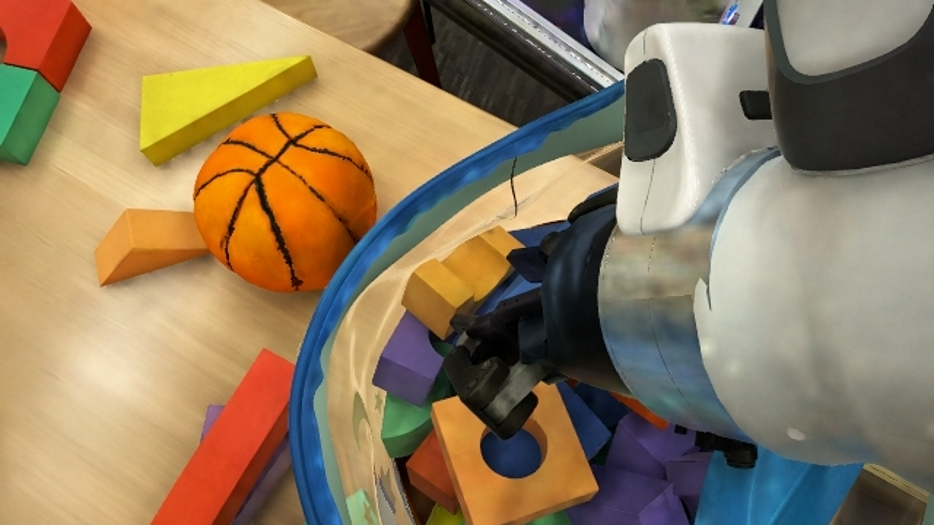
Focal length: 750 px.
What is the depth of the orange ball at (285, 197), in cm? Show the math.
Physical span ≈ 13.0 cm
Edges: (230, 269), (338, 131)
Apparent span = sqrt((338 - 230)^2 + (269 - 131)^2) = 175 px
Depth = focal length * physical span / apparent span = 750 * 13.0 / 175 = 55.7 cm
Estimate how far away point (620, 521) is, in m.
0.42
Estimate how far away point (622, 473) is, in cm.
45.1
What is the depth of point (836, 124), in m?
0.15
